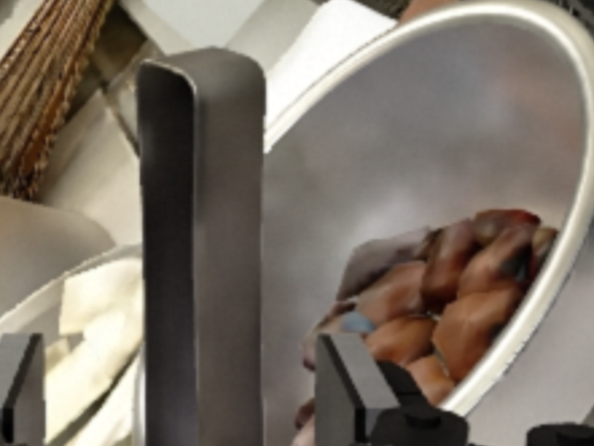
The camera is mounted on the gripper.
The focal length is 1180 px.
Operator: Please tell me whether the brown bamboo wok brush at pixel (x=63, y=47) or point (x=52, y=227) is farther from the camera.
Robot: Between the brown bamboo wok brush at pixel (x=63, y=47) and point (x=52, y=227), the greater distance from the camera belongs to the brown bamboo wok brush at pixel (x=63, y=47).
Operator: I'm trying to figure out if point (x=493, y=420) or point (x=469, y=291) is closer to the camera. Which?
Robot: In the comparison between point (x=493, y=420) and point (x=469, y=291), the closer to the camera is point (x=493, y=420).
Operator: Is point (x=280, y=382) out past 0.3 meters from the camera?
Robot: Yes.
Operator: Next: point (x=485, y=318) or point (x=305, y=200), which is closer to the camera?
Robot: Measured from the camera, the closer of point (x=485, y=318) and point (x=305, y=200) is point (x=485, y=318).
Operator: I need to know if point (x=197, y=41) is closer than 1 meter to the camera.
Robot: Yes.
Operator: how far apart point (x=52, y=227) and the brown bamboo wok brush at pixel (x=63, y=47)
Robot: The brown bamboo wok brush at pixel (x=63, y=47) lies at a distance from point (x=52, y=227) of about 0.193 meters.
